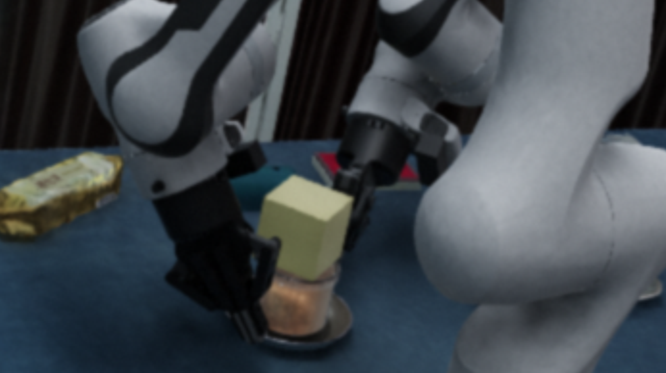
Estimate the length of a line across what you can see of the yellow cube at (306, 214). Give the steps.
Actual span ≈ 9.7 cm
Opposite edges: (285, 271), (318, 184)
Span in pixels = √((318 − 285)² + (271 − 184)²) = 93 px
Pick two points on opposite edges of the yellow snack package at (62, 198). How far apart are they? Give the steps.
Actual span ≈ 6.5 cm
Opposite edges: (47, 167), (73, 220)
Span in pixels = √((73 − 47)² + (220 − 167)²) = 59 px
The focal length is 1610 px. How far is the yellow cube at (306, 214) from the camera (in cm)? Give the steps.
Distance = focal length × actual span / span in pixels = 1610 × 9.7 / 93 = 167.9 cm
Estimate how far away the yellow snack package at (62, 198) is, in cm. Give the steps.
Distance = focal length × actual span / span in pixels = 1610 × 6.5 / 59 = 177.4 cm
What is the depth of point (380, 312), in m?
1.73
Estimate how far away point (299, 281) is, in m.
1.61
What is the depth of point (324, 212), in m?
1.60
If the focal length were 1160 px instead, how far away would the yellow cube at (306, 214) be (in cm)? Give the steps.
Distance = focal length × actual span / span in pixels = 1160 × 9.7 / 93 = 121.0 cm
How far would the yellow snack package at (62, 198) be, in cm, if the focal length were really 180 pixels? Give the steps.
Distance = focal length × actual span / span in pixels = 180 × 6.5 / 59 = 19.8 cm
